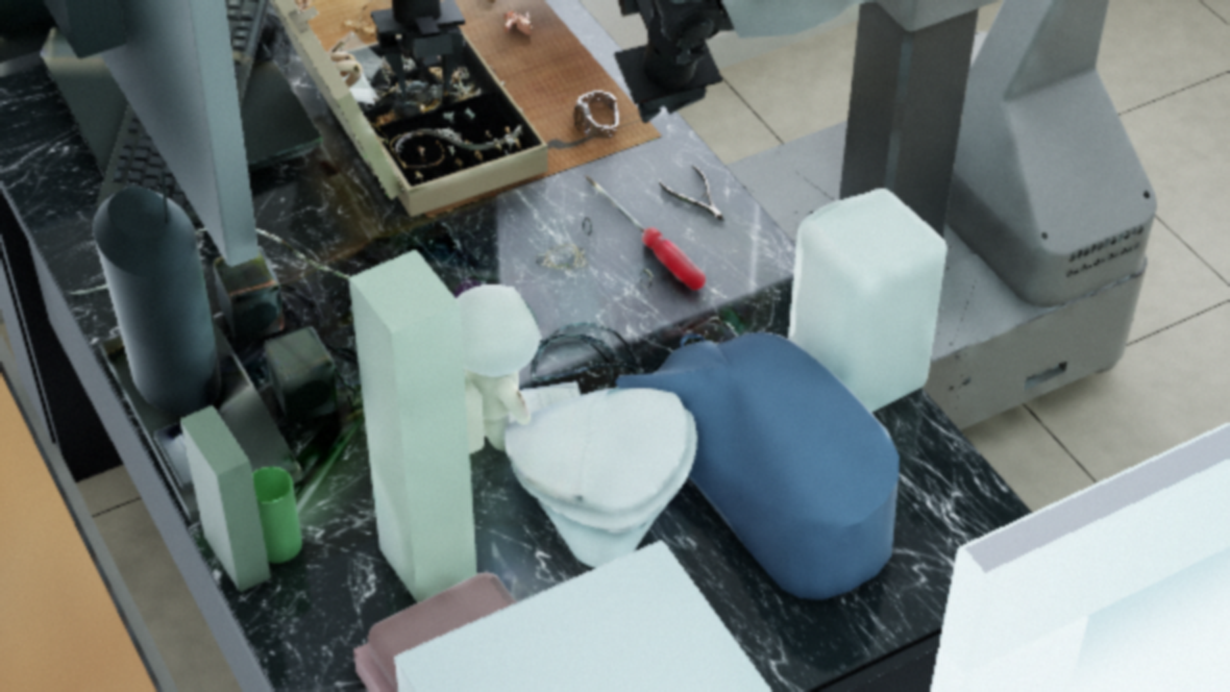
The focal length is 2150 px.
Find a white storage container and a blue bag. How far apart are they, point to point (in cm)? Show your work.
White storage container: at (838, 312), depth ≈ 216.3 cm
Blue bag: at (819, 487), depth ≈ 205.9 cm
Difference in the image plane ≈ 17.2 cm
Depth difference = 216.3 − 205.9 = 10.4 cm
Total distance = √(difference in the image plane² + depth difference²) = √(17.2² + 10.4²) = 20.1 cm
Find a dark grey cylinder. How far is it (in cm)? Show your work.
Pixel: (168, 320)
Opposite edges: (115, 310), (205, 285)
Span in pixels = √((205 − 115)² + (310 − 285)²) = 93 px
Real span ≈ 9.9 cm
Depth = focal length × real span / span in pixels = 2150 × 9.9 / 93 = 228.9 cm
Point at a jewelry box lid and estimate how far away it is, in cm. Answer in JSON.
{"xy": [285, 8], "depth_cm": 242.2}
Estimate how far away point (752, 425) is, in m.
2.132
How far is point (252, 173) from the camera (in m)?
2.545
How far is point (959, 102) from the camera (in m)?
2.987
